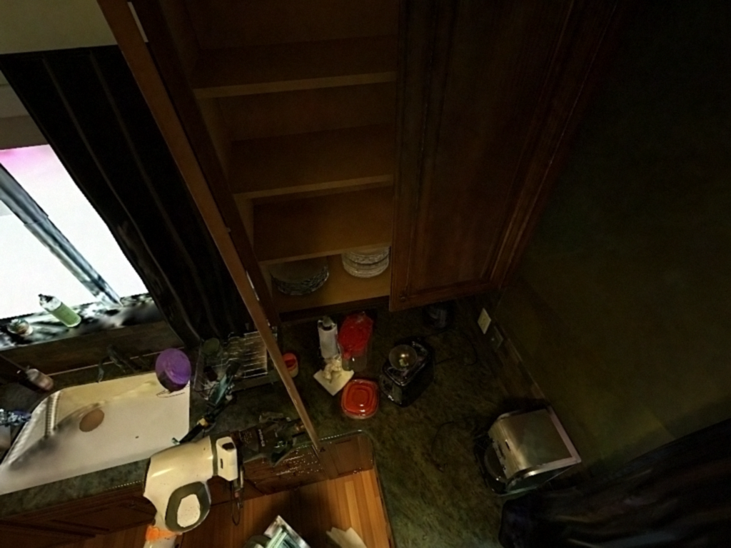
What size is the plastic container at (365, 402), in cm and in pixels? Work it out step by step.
Physical size ~ 15.8 cm
Opposite edges: (358, 415), (360, 379)
Size in pixels = sqrt((360 - 358)**2 + (415 - 379)**2) = 36 px
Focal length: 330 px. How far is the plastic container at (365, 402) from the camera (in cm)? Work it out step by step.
Depth = focal length * physical size / size in pixels = 330 * 15.8 / 36 = 144.8 cm
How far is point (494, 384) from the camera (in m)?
1.566
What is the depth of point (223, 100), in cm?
96.8
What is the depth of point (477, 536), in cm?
118.3
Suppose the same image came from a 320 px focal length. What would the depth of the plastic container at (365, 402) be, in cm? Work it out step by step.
Depth = focal length * physical size / size in pixels = 320 * 15.8 / 36 = 140.4 cm
